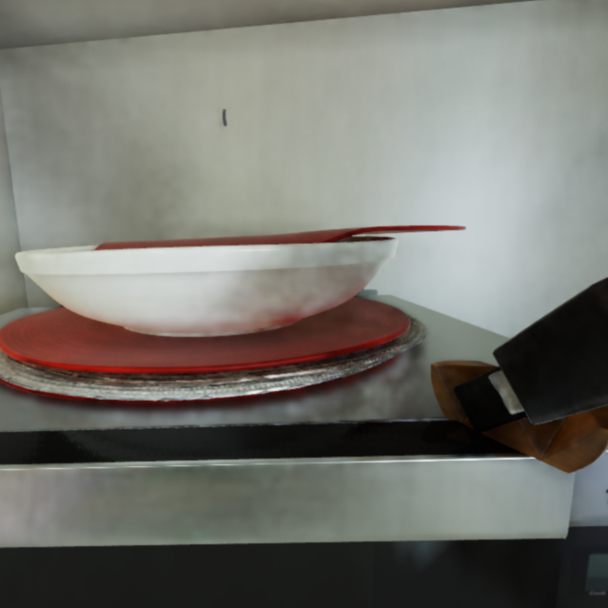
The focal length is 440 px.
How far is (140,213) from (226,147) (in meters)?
0.164

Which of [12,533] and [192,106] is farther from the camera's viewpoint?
[192,106]

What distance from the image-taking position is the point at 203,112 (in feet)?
2.070

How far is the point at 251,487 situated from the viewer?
18.2 cm

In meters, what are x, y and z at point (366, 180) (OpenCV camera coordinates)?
(0.078, -0.178, 0.669)

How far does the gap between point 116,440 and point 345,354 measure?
0.161 meters

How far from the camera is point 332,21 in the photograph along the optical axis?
0.632 m

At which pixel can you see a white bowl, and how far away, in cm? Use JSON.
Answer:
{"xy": [112, 281], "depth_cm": 25.2}

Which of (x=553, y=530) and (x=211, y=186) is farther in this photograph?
(x=211, y=186)

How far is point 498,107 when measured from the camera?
2.204 ft

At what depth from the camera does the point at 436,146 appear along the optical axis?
67.2cm

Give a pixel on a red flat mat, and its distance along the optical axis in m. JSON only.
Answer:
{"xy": [378, 321], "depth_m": 0.382}

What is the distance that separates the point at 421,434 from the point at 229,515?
0.306 feet

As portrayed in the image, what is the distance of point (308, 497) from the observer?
0.611ft

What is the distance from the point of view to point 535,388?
0.496 ft

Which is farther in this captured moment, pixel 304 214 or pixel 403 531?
pixel 304 214

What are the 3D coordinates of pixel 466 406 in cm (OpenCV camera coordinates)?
(6.8, 4.6, 20.9)

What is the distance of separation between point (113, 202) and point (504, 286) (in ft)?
1.969

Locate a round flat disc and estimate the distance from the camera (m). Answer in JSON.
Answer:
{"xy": [18, 376], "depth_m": 0.251}

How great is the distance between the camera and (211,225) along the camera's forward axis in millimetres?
656
